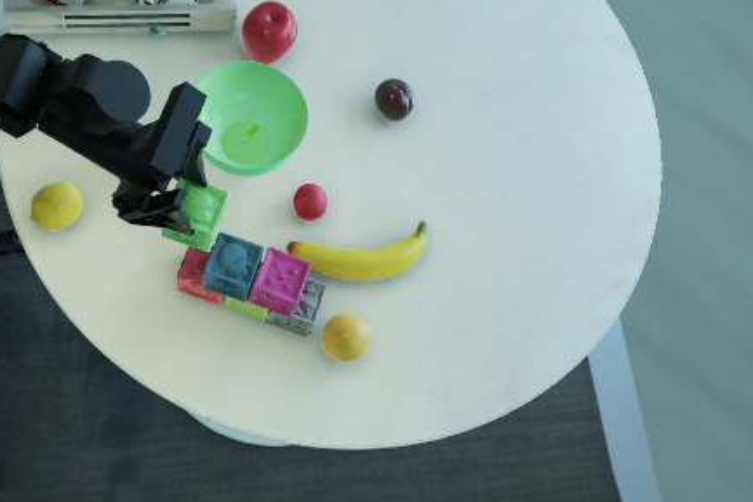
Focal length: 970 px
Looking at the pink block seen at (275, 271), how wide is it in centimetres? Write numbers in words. six centimetres
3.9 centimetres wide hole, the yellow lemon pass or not nope
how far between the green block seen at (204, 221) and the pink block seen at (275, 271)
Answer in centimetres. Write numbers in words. thirteen centimetres
